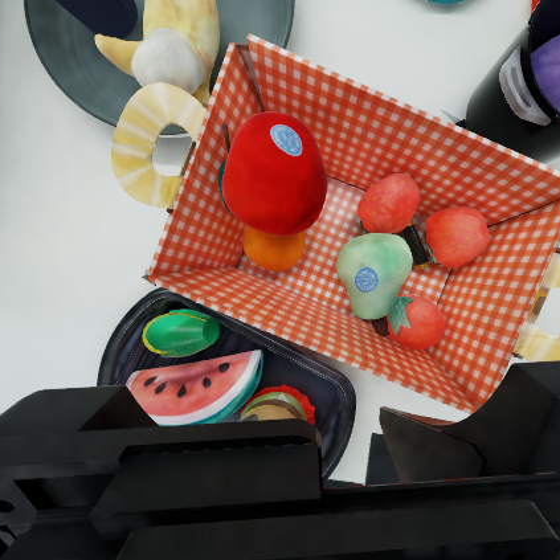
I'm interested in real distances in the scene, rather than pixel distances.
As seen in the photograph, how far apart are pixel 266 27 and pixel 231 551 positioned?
1.240ft

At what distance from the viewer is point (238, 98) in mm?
197

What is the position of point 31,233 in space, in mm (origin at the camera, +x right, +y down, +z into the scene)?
(-259, -49, 324)

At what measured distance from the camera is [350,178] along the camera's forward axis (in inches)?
9.52

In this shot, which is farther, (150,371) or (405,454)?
(150,371)

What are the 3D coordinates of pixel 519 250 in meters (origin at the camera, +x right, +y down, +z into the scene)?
(0.193, -0.023, 0.165)

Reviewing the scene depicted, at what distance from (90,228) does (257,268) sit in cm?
19.0

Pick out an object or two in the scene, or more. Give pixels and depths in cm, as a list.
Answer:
- red toy apple (277, 174): 15.2 cm
- green toy fruit (372, 298): 20.8 cm

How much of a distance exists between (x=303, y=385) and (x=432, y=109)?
32.8 centimetres

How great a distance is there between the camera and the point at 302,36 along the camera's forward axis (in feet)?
0.880

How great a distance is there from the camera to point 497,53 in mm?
230

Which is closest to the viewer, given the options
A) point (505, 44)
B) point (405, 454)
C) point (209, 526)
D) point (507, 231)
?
point (209, 526)

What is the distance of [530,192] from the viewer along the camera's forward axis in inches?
6.16

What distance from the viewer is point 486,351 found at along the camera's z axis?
162 millimetres

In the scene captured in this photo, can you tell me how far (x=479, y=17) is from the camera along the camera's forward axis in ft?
0.765

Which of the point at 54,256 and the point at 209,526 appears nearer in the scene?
the point at 209,526

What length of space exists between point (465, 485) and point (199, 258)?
0.216m

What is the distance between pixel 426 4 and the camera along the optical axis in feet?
0.799
